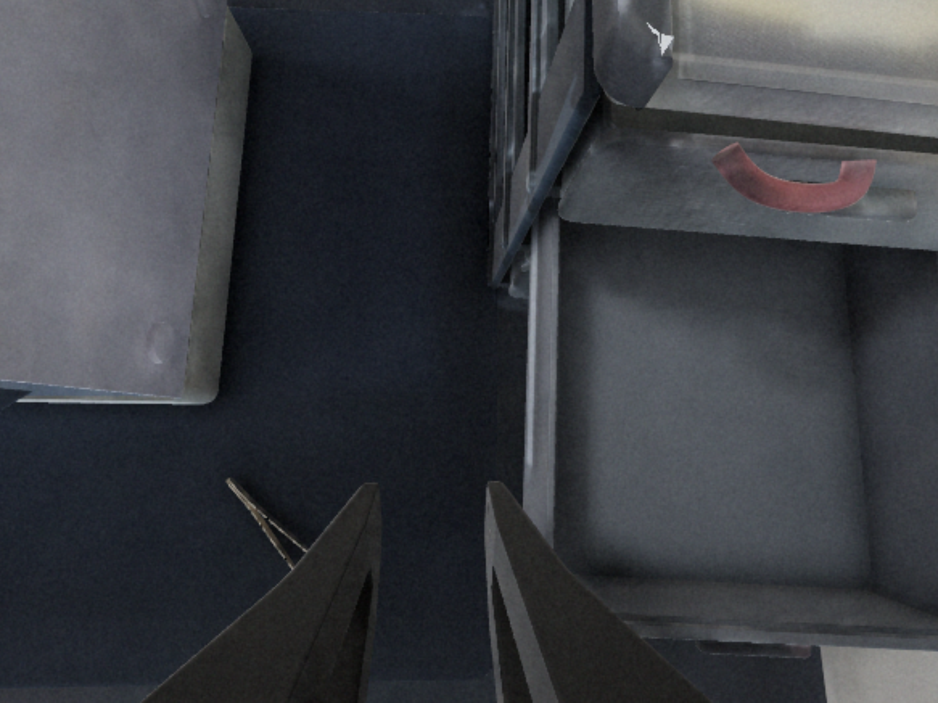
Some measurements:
Q: How would you describe where the tweezers near (256, 512) is, relative to the fingers, on all three gripper axes? In m, please.
A: left by 0.075 metres / down by 0.085 metres / forward by 0.086 metres
Q: How would you describe where pixel (197, 100) is, relative to the fingers, on all three gripper axes? In m, please.
A: left by 0.090 metres / up by 0.066 metres / forward by 0.143 metres
Q: In the left-right direction, how far is pixel (903, 412) from the fingers? In m, please.
A: right by 0.143 metres
Q: Depth to pixel (903, 412), please. In m, please.
A: 0.166 metres
